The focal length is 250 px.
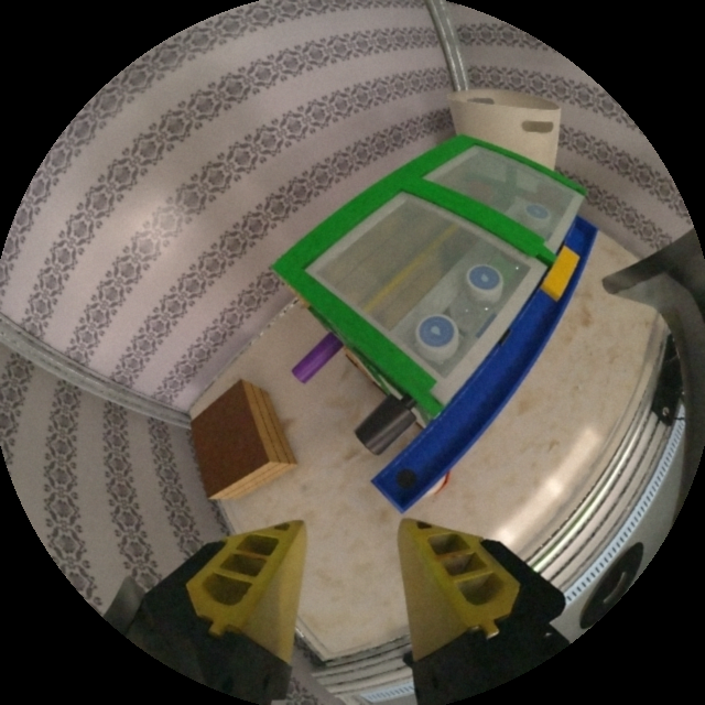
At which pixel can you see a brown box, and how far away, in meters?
[250, 424], 0.382 meters

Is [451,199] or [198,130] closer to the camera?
[451,199]

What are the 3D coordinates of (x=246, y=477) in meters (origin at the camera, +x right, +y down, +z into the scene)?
(-0.173, 0.203, 0.348)

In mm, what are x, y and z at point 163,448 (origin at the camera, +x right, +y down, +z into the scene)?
(-467, 238, 465)

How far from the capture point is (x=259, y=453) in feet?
1.161

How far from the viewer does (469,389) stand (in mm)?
168

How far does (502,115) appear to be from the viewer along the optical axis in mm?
239

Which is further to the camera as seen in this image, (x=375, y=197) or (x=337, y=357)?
(x=337, y=357)

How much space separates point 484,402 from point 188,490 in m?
0.629

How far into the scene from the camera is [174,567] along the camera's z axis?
25.0 centimetres

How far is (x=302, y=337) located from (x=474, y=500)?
44.9cm

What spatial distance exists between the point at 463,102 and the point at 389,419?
558 mm

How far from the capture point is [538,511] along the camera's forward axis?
0.802 ft

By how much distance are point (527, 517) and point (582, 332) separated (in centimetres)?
33.0

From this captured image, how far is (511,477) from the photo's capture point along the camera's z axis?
0.285 meters

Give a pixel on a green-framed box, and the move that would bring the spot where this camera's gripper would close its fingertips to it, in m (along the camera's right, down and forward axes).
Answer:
[361,340], offset (0.005, -0.077, 0.063)

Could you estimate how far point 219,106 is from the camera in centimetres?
23.3

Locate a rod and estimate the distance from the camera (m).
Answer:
[305,371], 0.220 m

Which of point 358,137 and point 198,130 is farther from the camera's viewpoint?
point 358,137

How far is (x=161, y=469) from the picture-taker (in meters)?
0.413
